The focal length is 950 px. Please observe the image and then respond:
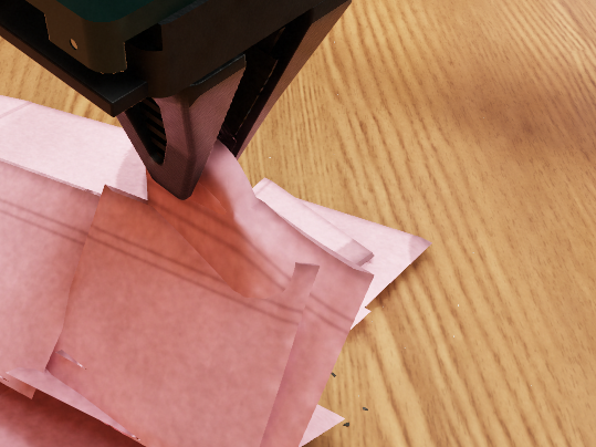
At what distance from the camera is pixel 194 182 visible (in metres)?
0.280

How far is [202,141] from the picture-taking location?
9.91 inches

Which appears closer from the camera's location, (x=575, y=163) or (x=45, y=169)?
(x=45, y=169)

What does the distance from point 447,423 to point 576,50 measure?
0.413 meters

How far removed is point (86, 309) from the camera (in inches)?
12.63

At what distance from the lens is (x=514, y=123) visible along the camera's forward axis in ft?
2.000

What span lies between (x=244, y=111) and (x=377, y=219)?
0.241m

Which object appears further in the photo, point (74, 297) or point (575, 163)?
point (575, 163)

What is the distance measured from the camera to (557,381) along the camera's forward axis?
1.374 feet

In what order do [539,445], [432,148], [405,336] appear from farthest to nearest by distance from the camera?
[432,148]
[405,336]
[539,445]

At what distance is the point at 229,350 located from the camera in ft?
0.955

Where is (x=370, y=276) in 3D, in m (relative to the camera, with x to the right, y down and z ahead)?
(0.021, 0.015, 0.275)

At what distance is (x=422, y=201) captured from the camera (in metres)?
0.525

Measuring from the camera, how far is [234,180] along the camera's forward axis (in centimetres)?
28.3

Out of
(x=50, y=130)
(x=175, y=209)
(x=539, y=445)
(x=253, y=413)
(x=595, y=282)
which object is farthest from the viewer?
(x=50, y=130)

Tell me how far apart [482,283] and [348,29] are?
0.294 metres

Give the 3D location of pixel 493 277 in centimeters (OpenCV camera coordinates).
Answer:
(9.8, 2.7, 47.6)

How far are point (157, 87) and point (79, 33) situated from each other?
2.3 centimetres

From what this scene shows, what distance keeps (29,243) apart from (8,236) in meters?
0.011

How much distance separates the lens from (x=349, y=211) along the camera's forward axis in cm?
51.0

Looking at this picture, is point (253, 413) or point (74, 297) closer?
point (253, 413)

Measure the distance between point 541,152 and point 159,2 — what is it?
42.7cm

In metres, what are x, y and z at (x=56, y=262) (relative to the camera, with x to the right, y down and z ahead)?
(-0.085, 0.014, 0.333)
